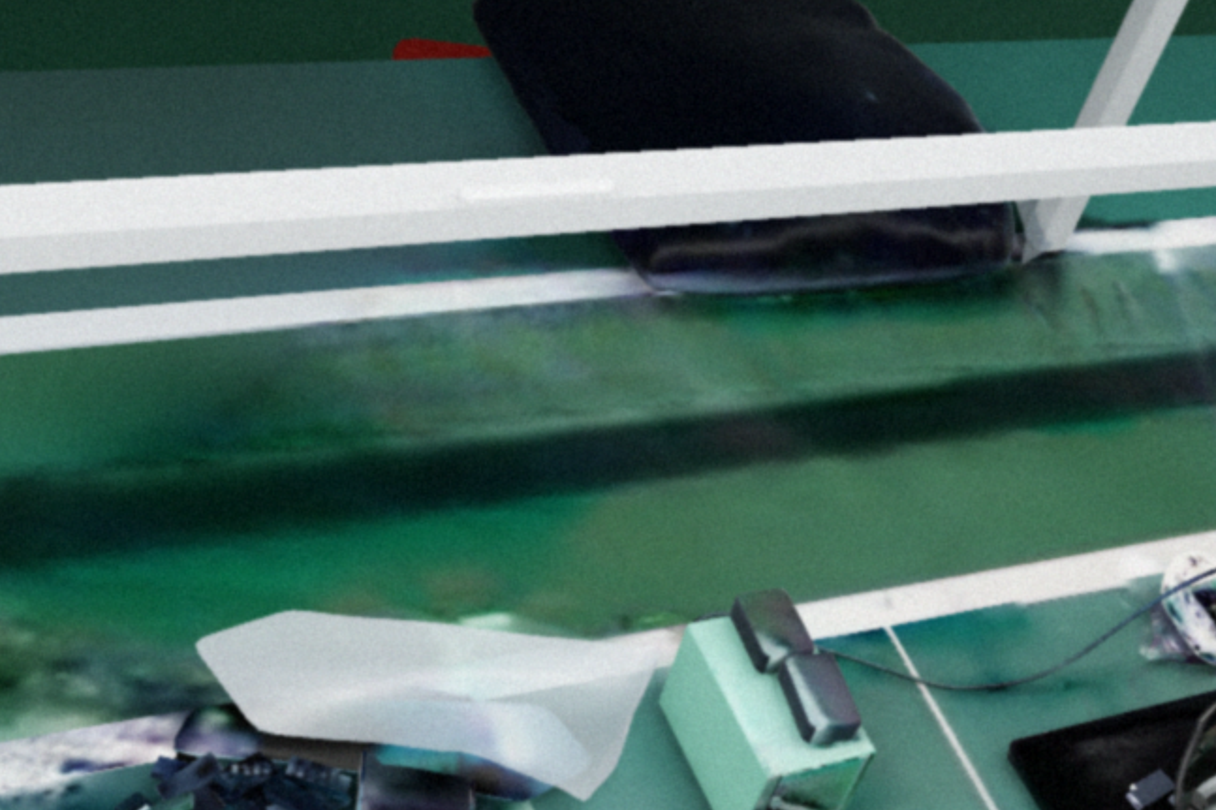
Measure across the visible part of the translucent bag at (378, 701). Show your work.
Actual span: about 27.1 cm
Opposite edges: (222, 684), (627, 729)
Span in pixels = sqrt((627 - 222)^2 + (729 - 684)^2) = 407 px
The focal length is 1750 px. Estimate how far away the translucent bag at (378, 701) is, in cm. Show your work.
Distance from the camera = focal length * actual span / span in pixels = 1750 * 27.1 / 407 = 116.5 cm
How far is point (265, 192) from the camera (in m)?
0.869
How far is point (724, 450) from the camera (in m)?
1.484
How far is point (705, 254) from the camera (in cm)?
158.6
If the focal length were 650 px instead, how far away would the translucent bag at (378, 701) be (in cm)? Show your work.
Distance from the camera = focal length * actual span / span in pixels = 650 * 27.1 / 407 = 43.3 cm
